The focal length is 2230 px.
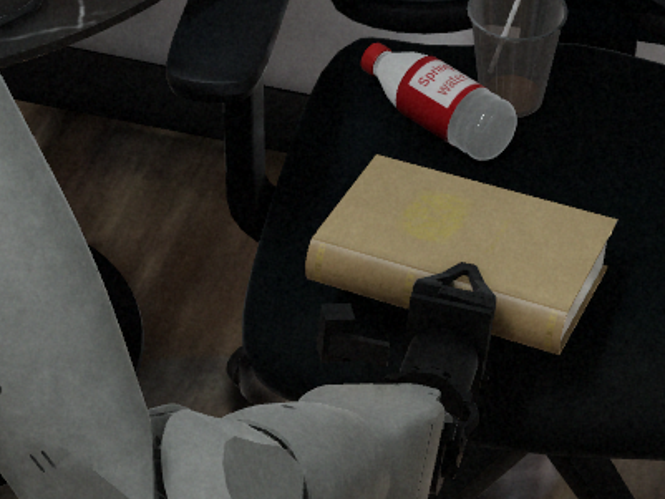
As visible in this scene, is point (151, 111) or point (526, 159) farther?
point (151, 111)

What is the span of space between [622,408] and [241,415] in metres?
0.568

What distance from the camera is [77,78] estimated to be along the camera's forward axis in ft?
9.191

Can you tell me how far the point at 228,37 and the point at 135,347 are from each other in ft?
2.354

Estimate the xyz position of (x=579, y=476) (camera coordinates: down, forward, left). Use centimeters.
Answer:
(22.7, 222.8, -24.7)

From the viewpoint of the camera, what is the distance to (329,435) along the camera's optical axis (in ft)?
4.642

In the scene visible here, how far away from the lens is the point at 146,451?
1200mm

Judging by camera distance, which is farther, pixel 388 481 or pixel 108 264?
pixel 108 264

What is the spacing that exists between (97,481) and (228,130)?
2.860 ft

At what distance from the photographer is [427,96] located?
2.084 meters

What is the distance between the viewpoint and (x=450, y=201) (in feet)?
6.332

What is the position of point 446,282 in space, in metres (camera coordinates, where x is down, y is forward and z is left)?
(0.027, 1.815, -0.093)

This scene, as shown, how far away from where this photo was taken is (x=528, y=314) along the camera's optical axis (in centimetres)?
181.2

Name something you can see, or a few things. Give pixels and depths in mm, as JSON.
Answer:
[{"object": "water bottle", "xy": [433, 98], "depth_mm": 2079}, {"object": "tan book", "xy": [378, 224], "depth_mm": 1889}, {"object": "clear drink cup", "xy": [508, 25], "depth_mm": 2108}]

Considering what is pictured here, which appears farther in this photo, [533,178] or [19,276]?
[533,178]

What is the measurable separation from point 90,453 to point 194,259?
57.65 inches

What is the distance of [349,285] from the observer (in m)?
1.865

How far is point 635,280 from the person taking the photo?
77.80 inches
